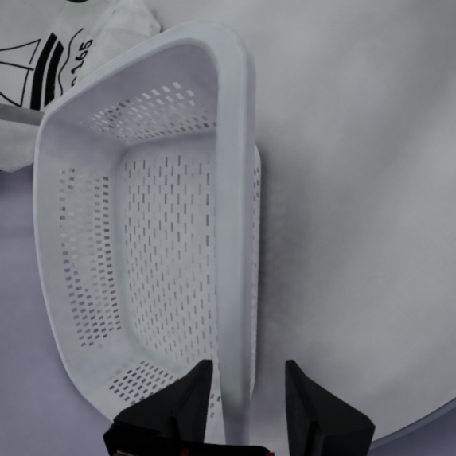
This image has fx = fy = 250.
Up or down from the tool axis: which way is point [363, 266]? In the tool frame, pointing straight at point [363, 266] requires the gripper to move up.
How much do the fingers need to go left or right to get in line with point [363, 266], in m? Estimate: 0.089 m right.
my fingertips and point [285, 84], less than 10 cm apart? No.
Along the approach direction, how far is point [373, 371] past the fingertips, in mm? About 46 mm, forward only.
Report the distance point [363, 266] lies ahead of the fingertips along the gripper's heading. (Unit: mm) Estimated 33 mm.
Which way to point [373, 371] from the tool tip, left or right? Right.
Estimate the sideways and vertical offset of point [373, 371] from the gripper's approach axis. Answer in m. It's 0.112 m right and 0.029 m down in the gripper's frame.
